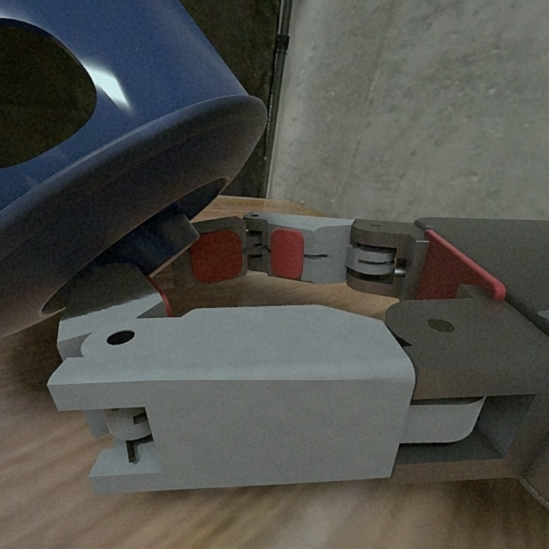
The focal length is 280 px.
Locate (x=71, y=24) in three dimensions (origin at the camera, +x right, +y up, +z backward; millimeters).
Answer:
(-44, 54, -60)

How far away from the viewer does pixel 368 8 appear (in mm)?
534

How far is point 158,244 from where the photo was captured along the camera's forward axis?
11.5 centimetres

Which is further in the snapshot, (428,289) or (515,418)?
(428,289)

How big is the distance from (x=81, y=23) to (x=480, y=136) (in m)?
0.538

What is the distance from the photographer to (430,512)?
108 millimetres

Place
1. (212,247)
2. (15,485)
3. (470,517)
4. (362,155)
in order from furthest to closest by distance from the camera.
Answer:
1. (362,155)
2. (212,247)
3. (470,517)
4. (15,485)

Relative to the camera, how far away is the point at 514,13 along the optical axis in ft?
1.274

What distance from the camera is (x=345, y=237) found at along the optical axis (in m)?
0.165

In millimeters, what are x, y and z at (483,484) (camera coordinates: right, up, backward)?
(92, -93, -123)

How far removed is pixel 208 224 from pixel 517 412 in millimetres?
156

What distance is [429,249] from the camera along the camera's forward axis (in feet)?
0.434

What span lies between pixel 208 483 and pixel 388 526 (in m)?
0.077

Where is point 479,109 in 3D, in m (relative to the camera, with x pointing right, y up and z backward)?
(0.313, 0.252, -0.428)

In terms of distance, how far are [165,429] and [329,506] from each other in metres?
0.080

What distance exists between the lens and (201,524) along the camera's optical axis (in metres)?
0.090

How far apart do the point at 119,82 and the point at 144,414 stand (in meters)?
0.078

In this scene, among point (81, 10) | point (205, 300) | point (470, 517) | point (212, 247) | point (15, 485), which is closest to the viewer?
point (81, 10)

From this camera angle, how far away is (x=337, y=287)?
28.6cm

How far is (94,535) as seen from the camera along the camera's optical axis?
0.270 feet

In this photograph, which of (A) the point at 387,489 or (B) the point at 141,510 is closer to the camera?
(B) the point at 141,510

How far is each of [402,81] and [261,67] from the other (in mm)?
288

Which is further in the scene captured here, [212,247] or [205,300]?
[205,300]
